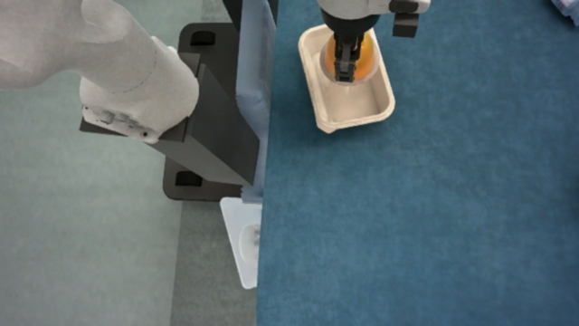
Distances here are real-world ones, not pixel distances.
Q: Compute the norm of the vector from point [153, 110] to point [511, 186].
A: 585 mm
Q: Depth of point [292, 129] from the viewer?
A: 723 mm
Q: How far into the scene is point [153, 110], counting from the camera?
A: 687 mm
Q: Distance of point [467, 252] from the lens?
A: 638 mm
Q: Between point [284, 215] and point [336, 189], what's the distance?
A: 95 mm
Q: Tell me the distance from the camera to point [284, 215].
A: 690 mm
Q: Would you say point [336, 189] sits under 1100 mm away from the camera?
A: yep
